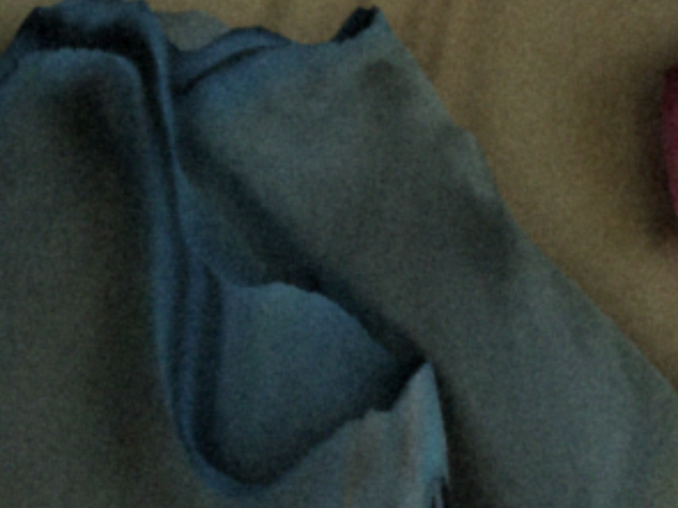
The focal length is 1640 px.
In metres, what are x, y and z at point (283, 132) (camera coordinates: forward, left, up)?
(0.340, 0.011, 0.025)

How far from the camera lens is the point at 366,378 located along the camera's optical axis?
297 millimetres

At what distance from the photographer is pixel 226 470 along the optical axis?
0.298 m

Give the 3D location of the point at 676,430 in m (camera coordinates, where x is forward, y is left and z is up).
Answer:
(0.325, -0.066, -0.034)

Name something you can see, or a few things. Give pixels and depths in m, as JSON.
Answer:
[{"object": "blue cloth", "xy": [104, 339], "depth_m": 0.304}]

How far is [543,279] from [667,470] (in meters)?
0.046

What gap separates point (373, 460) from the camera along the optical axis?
28.0 centimetres

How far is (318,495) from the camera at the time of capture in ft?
0.920

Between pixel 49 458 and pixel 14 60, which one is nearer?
pixel 49 458

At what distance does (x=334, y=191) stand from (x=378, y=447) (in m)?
0.068

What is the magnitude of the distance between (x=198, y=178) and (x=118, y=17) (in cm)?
4.7

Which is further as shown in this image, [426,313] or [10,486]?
[426,313]

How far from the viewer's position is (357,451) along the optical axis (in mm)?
281

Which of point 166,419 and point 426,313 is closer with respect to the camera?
point 166,419

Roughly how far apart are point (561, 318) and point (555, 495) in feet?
0.129

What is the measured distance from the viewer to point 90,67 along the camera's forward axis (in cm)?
34.2

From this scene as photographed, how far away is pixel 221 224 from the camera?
1.040ft

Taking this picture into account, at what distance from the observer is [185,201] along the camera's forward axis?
317 mm
